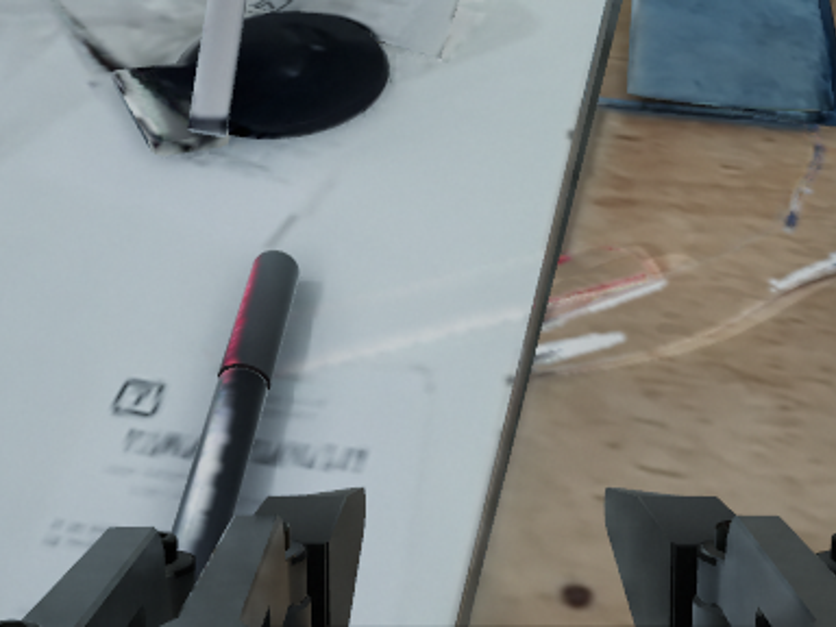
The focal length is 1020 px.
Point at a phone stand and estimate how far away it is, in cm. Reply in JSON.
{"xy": [292, 59], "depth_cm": 41.5}
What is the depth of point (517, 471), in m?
0.286
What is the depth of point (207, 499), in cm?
25.7
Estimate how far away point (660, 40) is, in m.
0.420
